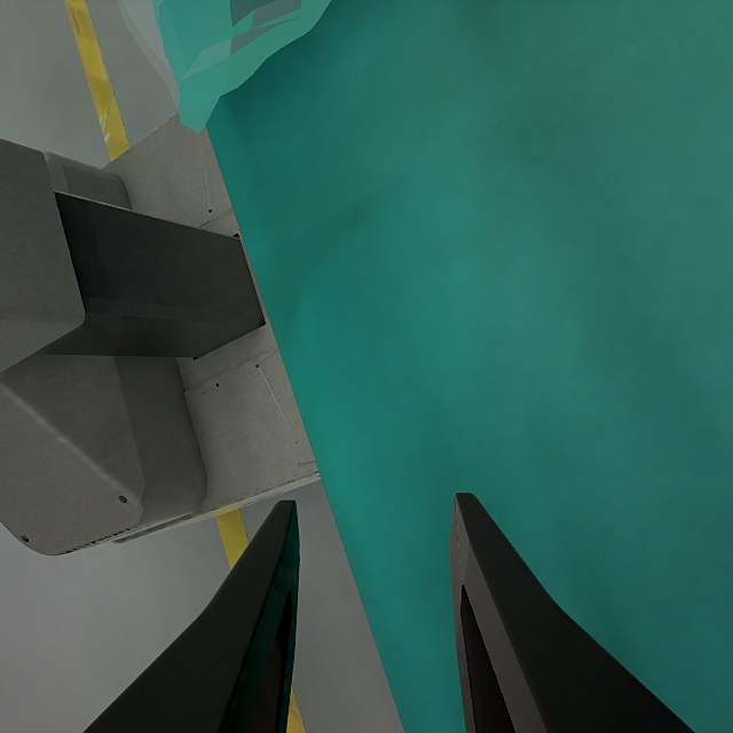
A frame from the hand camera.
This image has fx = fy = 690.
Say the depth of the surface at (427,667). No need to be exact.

8 inches, roughly.

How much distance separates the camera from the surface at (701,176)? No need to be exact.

Around 7 inches.

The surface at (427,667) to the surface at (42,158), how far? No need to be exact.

They're about 22 inches apart.

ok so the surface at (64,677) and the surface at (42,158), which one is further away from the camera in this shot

The more distant is the surface at (64,677).

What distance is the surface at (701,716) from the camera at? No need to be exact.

Somewhere near 7 inches.

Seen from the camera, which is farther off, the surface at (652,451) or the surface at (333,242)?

It's the surface at (333,242).

